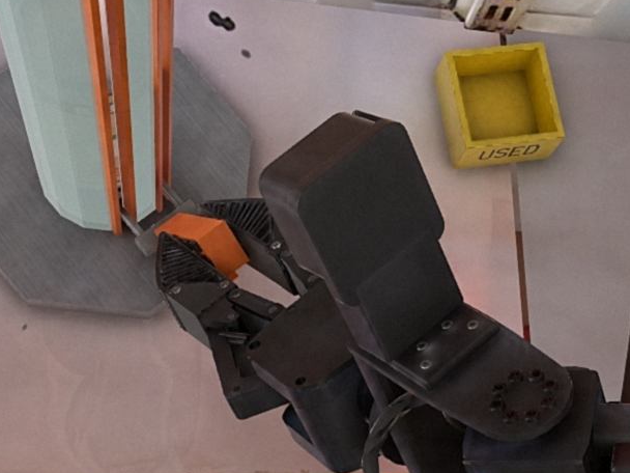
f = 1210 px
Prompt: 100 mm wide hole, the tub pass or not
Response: yes

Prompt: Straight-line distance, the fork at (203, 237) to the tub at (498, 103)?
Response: 243 mm

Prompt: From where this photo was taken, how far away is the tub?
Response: 723 mm

